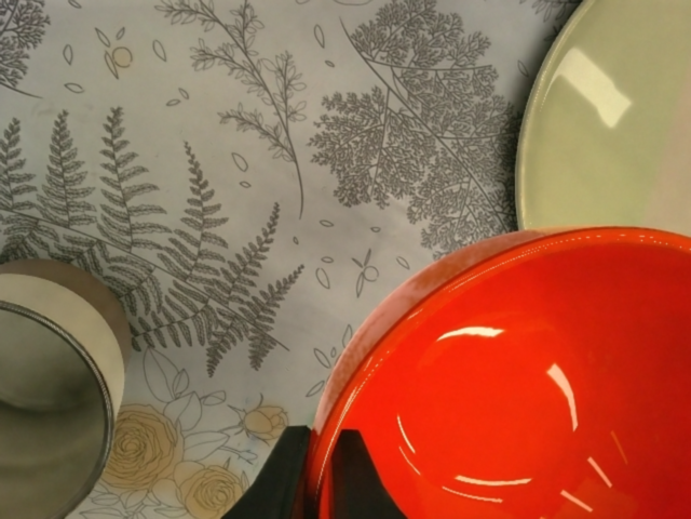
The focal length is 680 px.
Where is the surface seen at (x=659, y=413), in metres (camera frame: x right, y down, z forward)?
(0.081, 0.040, 0.175)

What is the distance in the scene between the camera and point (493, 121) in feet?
0.954

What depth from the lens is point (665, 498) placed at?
172mm

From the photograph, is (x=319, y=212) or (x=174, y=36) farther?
(x=319, y=212)

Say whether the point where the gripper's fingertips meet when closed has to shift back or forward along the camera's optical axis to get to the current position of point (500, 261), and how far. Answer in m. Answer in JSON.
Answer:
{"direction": "back", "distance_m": 0.028}

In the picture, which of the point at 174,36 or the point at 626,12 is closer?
the point at 174,36

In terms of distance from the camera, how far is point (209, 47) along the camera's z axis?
0.264m

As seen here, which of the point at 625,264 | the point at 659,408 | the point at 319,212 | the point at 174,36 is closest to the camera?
the point at 625,264

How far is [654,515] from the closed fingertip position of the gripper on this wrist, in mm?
90

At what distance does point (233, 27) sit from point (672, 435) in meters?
0.207

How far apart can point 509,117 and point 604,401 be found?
0.148 metres

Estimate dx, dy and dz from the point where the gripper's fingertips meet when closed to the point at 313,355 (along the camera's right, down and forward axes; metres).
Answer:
(-0.009, -0.007, 0.151)

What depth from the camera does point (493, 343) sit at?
0.177 m

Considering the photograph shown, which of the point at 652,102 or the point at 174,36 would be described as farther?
the point at 652,102

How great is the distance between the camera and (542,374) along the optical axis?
182 millimetres

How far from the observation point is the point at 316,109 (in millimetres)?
276

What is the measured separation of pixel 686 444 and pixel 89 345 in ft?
0.540

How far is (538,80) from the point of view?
0.275m

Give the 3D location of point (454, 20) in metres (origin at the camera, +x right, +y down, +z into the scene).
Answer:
(0.045, -0.099, 0.280)

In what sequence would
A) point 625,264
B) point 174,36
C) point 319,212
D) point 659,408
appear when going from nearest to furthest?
1. point 625,264
2. point 659,408
3. point 174,36
4. point 319,212

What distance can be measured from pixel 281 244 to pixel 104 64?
9.8 cm

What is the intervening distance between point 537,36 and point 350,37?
0.265 feet

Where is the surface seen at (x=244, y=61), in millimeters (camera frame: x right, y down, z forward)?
(-40, -78, 267)

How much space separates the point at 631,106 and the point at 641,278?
6.48 inches

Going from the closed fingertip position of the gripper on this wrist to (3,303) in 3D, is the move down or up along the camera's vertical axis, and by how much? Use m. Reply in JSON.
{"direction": "up", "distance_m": 0.037}

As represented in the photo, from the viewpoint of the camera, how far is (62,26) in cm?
25.3

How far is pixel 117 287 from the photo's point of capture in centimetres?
27.4
